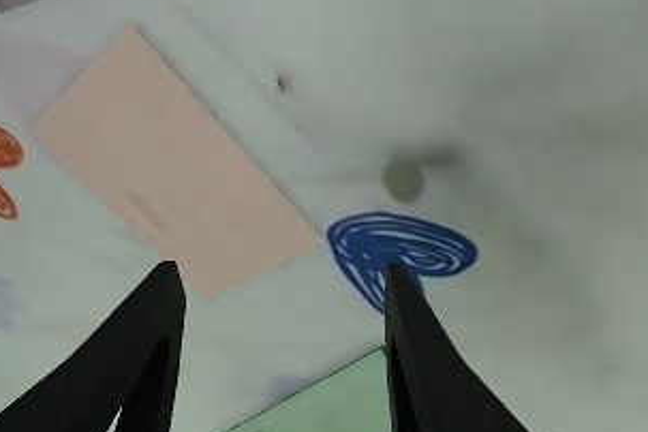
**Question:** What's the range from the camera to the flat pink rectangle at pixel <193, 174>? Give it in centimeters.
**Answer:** Roughly 29.3 cm from the viewpoint.

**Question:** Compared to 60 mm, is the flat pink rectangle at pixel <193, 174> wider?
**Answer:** Yes.

